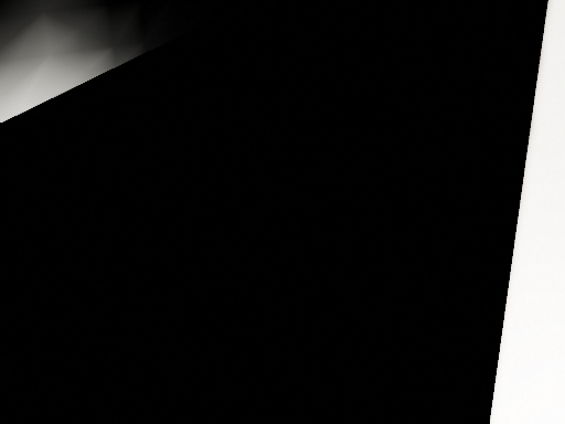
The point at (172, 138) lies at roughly 3.3 m from the camera.
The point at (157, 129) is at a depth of 3.3 m.
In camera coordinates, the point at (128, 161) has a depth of 3.3 m.
